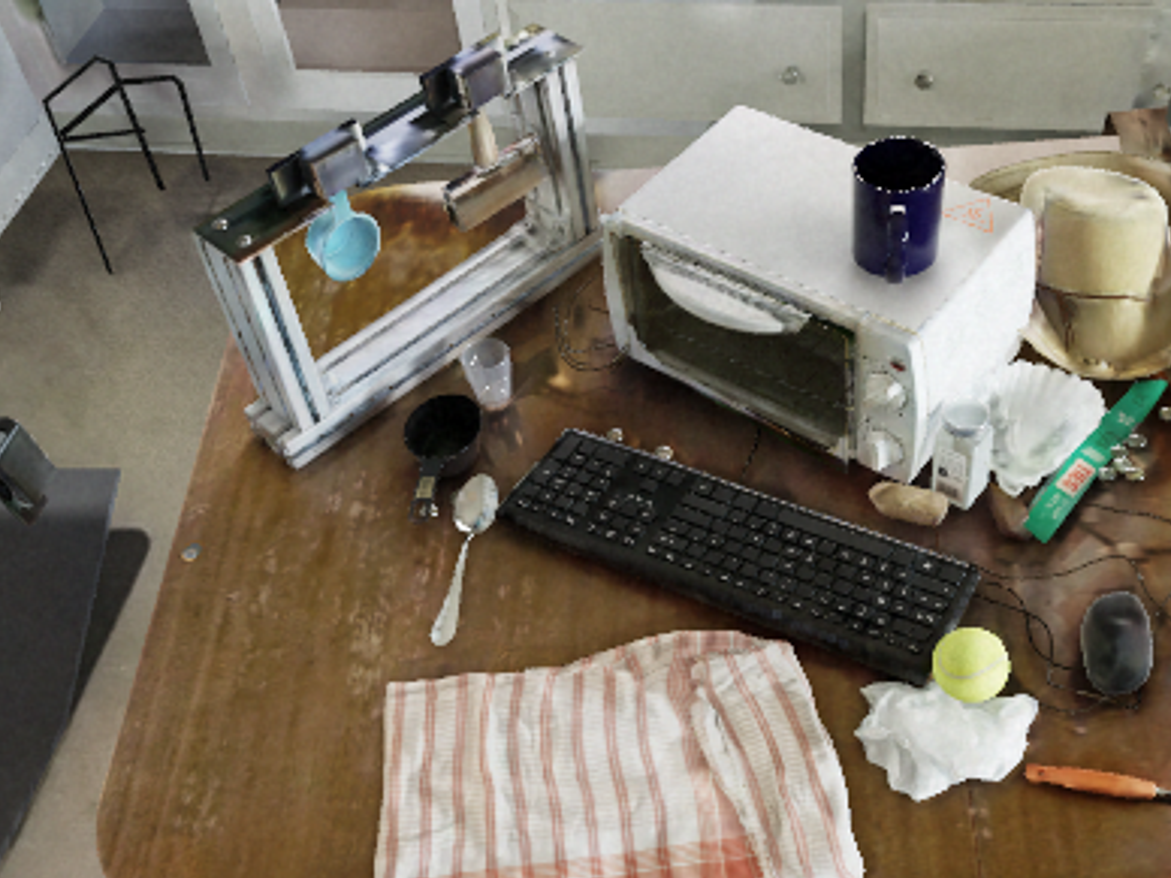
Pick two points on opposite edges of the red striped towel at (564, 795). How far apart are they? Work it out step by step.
True size ≈ 39.4 cm
Opposite edges: (380, 822), (835, 756)
Apparent size = sqrt((835 - 380)^2 + (822 - 756)^2) = 460 px
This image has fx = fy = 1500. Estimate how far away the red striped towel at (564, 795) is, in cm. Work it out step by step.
Depth = focal length * true size / apparent size = 1500 * 39.4 / 460 = 128.5 cm
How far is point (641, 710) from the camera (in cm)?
133.0
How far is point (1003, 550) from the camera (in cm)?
141.6
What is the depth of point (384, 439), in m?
1.584
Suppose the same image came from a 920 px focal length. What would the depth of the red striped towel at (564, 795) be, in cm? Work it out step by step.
Depth = focal length * true size / apparent size = 920 * 39.4 / 460 = 78.8 cm
